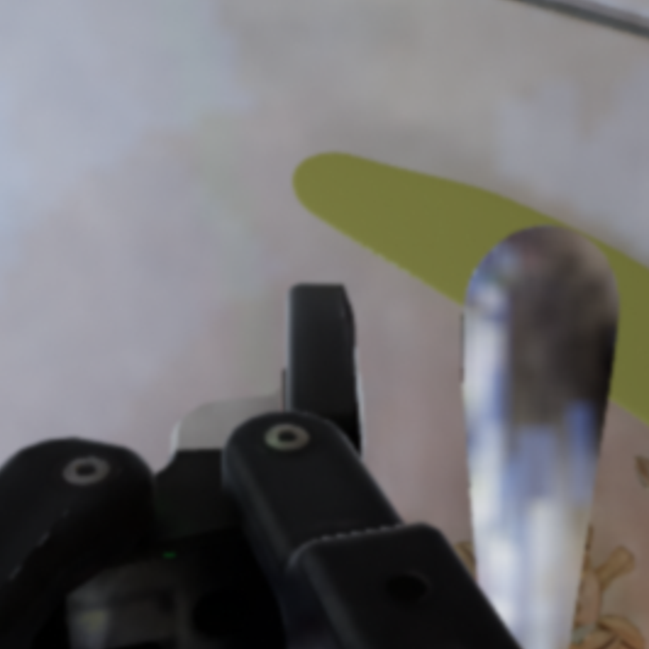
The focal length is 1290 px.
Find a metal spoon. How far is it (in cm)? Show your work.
Position in the image: (518, 423)
Edge pixels: (466, 435), (599, 452)
Span in pixels = √((599 - 466)² + (452 - 435)²) = 134 px
Physical span ≈ 1.6 cm
Depth = focal length × physical span / span in pixels = 1290 × 1.6 / 134 = 15.4 cm
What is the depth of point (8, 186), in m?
0.221
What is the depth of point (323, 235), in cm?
22.3
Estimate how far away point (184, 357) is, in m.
0.214
